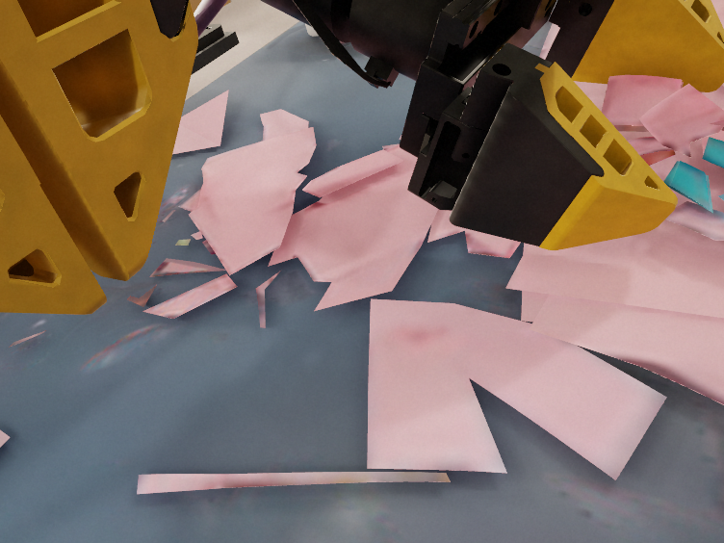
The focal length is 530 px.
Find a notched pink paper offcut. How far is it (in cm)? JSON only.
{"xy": [444, 352], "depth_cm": 17.9}
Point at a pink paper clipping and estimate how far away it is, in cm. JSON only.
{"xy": [232, 218], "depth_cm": 26.8}
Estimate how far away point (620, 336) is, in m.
0.166
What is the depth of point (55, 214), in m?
0.063
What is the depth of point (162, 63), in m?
0.068
